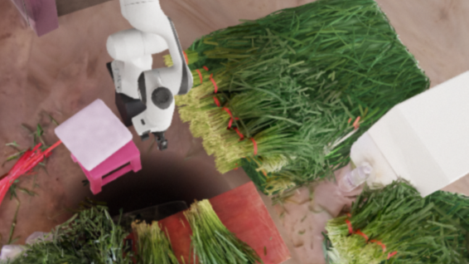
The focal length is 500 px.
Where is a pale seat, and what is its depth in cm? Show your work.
Position in the image: (86, 135)
Endpoints: (70, 151), (115, 117)
Span in the image = sqrt((115 - 70)^2 + (151 - 117)^2) = 56 px
True span ≈ 24.1 cm
Depth = focal length * true span / span in the image = 500 * 24.1 / 56 = 215.2 cm
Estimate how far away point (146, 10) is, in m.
1.56
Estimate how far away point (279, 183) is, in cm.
233.3
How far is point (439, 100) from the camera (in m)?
2.09
